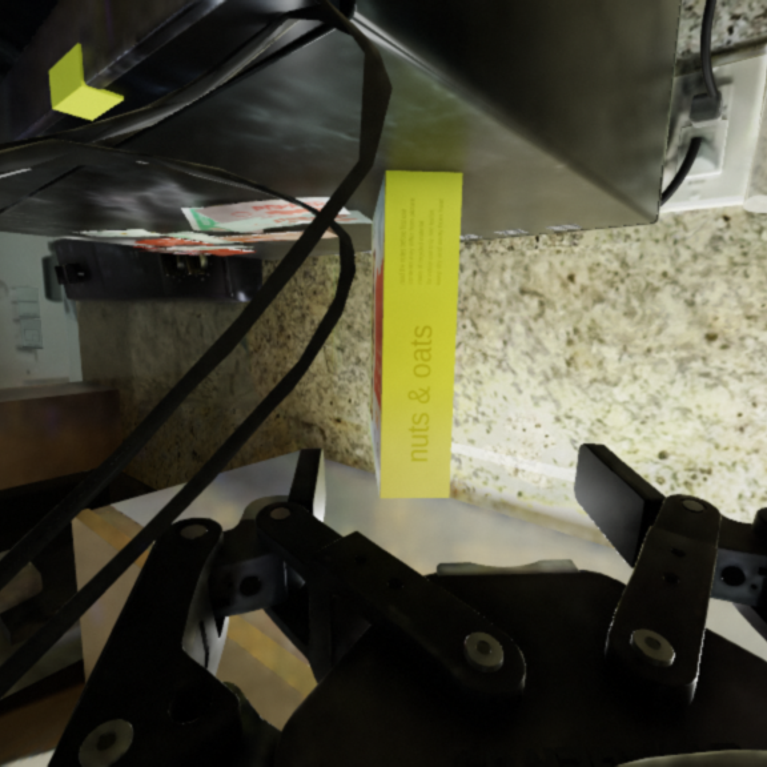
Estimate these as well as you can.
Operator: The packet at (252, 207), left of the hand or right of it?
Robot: left
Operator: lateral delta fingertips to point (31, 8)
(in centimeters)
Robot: 14.1 centimeters to the left
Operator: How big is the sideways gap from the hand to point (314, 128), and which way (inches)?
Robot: 1.8 inches to the left
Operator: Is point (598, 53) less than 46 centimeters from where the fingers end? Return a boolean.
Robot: true
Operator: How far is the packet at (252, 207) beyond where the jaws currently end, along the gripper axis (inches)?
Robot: 6.1 inches
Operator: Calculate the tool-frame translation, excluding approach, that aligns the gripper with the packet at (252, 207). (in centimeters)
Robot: 9.6 centimeters to the left, then 9.4 centimeters up
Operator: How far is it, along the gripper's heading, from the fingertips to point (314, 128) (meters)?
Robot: 0.035 meters
